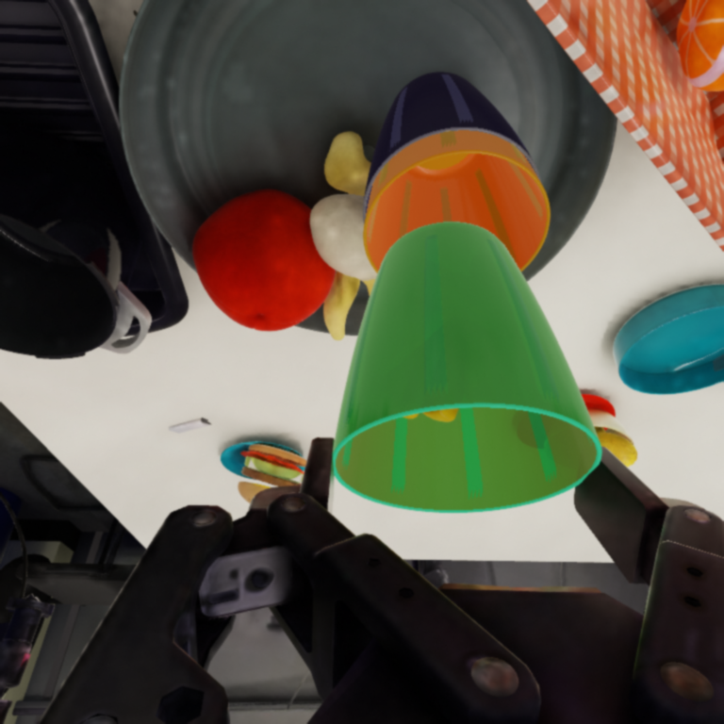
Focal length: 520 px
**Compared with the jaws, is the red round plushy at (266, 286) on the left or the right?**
To grasp the red round plushy at (266, 286), the jaws have to slide left.

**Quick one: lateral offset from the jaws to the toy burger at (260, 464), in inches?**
The arm's lateral step to align the jaws with the toy burger at (260, 464) is 5.3 inches to the left.

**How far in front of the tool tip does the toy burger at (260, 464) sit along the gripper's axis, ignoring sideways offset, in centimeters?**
The gripper's remaining advance to be level with the toy burger at (260, 464) is 33.8 centimeters.

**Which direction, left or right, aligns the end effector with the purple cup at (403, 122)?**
Aligning the TCP with the purple cup at (403, 122) requires a shift to the left.

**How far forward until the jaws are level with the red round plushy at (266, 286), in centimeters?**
Projected onto the approach axis, the distance from the fingertips to the red round plushy at (266, 286) comes to 12.5 centimeters.

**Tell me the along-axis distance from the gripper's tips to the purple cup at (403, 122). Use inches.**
The fingertips would draw level with the purple cup at (403, 122) after a forward move of 3.3 inches.

